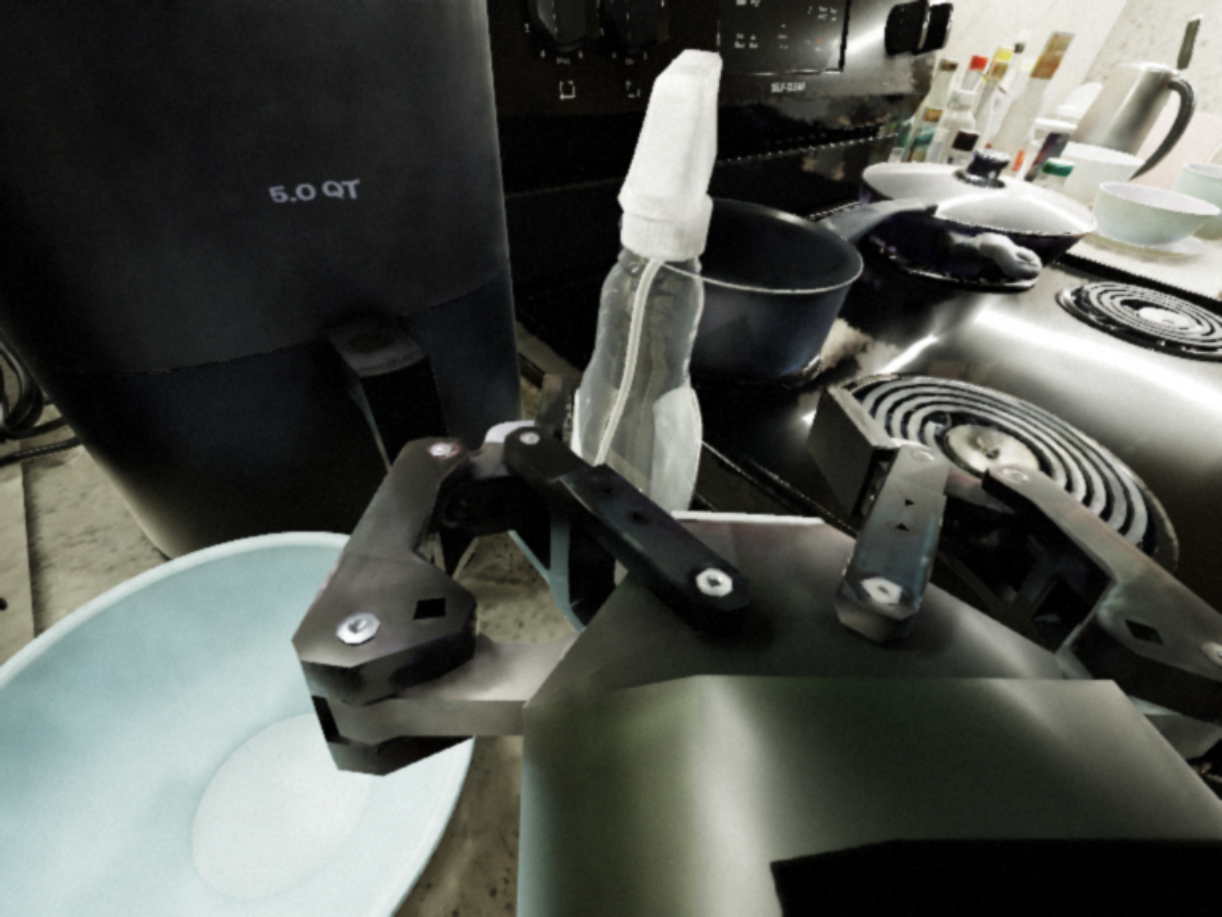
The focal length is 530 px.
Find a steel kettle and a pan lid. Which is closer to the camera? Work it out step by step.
Steel kettle: at (1113, 124), depth ≈ 117.1 cm
Pan lid: at (988, 191), depth ≈ 61.4 cm
Comparison: 61.4 < 117.1
Closer to the camera: pan lid
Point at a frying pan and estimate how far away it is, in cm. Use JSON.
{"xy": [1025, 255], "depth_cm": 44.3}
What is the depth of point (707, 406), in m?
0.412
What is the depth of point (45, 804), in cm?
20.2
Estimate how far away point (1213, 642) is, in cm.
7.9
